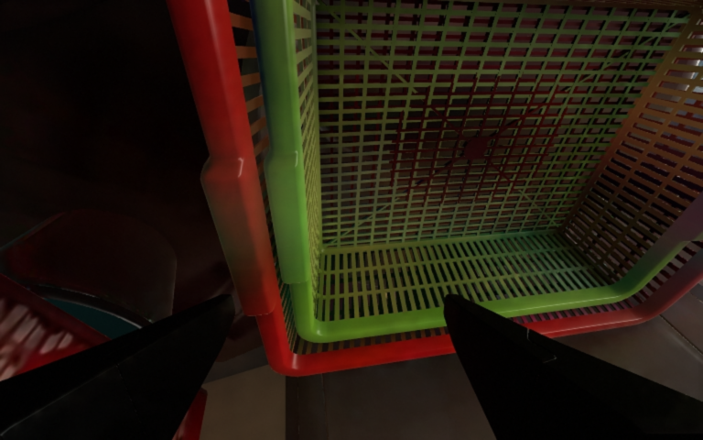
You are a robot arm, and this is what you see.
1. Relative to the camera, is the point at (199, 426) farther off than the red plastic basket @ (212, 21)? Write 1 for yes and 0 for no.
1
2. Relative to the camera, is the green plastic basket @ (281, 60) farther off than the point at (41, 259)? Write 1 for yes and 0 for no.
0
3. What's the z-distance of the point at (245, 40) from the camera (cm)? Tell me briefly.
The point at (245, 40) appears at a camera distance of 34.1 cm.
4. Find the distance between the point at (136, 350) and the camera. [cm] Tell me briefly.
In this image, the depth of the point at (136, 350) is roughly 7.3 cm.
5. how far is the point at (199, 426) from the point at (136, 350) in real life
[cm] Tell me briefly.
A string stretched from the point at (136, 350) to the point at (199, 426) would measure 49.7 cm.
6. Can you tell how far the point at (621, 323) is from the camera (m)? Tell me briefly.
Seen from the camera, the point at (621, 323) lies at a depth of 0.260 m.
